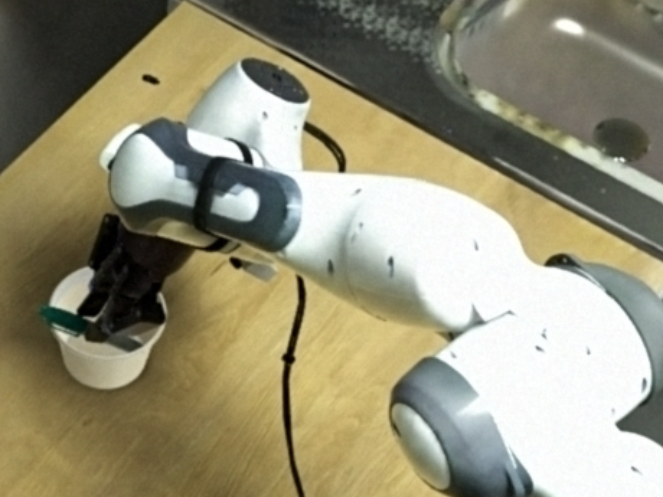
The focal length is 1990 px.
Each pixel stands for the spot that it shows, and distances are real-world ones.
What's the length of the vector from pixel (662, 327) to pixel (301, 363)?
My estimate is 0.66 metres.
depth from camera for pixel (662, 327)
About 1.44 metres from the camera.
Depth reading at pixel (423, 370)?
I'd estimate 1.40 metres.
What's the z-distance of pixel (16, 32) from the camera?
Depth: 2.87 metres.
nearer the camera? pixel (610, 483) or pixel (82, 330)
Pixel (610, 483), it seems.
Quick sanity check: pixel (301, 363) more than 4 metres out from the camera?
no
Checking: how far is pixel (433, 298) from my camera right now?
1.43 metres from the camera.
